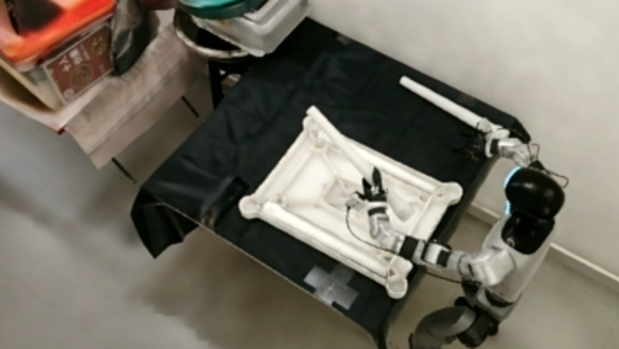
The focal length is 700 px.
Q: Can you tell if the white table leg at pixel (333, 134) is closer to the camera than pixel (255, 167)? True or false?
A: True
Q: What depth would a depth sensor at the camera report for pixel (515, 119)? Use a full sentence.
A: The distance from the camera to pixel (515, 119) comes out to 7.8 ft.
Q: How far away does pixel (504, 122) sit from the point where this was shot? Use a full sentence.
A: Pixel (504, 122) lies at roughly 7.7 ft from the camera.
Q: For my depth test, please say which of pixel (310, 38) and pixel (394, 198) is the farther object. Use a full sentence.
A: In terms of distance to the camera, between pixel (310, 38) and pixel (394, 198) the larger belongs to pixel (310, 38).
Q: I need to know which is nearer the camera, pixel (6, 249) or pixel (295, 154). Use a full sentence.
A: In this photo, of pixel (6, 249) and pixel (295, 154), the one closer to the camera is pixel (295, 154).
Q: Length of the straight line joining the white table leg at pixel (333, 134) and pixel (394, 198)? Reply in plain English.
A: Straight-line distance, the white table leg at pixel (333, 134) to pixel (394, 198): 0.8 ft.
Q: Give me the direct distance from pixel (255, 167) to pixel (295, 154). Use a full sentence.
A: The vector from pixel (255, 167) to pixel (295, 154) has a length of 0.5 ft.
